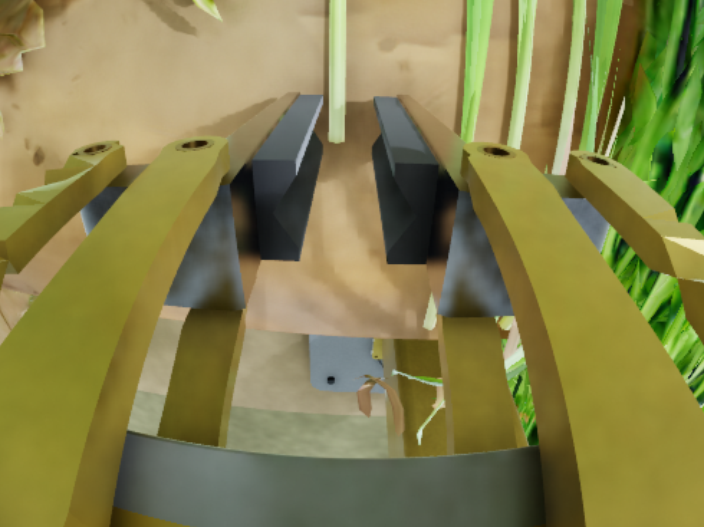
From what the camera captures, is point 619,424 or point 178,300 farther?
point 178,300

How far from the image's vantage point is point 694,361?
10.3cm

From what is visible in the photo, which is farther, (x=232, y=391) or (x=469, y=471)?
(x=232, y=391)

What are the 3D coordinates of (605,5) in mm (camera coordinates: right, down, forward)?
(96, -92, 103)

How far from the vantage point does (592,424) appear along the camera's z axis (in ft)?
0.054

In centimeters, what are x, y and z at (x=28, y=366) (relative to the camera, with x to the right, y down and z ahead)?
(-1.9, 0.7, 1.7)

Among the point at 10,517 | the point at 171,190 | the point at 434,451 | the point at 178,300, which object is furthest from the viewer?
the point at 434,451

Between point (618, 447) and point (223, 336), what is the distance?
0.055m

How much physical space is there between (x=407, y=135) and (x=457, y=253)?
0.033 metres

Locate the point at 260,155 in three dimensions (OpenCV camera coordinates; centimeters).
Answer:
(-1.6, -1.8, 6.5)

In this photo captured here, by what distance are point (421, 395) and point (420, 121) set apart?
0.463 meters

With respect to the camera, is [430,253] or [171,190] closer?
[171,190]

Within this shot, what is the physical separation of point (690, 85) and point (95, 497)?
0.152 metres

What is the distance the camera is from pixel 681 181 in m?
0.098

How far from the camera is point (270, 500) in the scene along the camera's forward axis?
1.8 cm

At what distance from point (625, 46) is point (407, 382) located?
18.60 inches

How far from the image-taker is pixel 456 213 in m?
0.054

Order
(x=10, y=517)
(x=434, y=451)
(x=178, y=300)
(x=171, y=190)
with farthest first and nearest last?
(x=434, y=451) → (x=178, y=300) → (x=171, y=190) → (x=10, y=517)

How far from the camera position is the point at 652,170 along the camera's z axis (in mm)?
106

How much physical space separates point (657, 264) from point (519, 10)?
0.382ft

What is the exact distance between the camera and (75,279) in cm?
2.5

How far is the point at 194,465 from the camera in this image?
0.062 ft

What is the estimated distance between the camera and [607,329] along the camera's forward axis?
0.072 ft
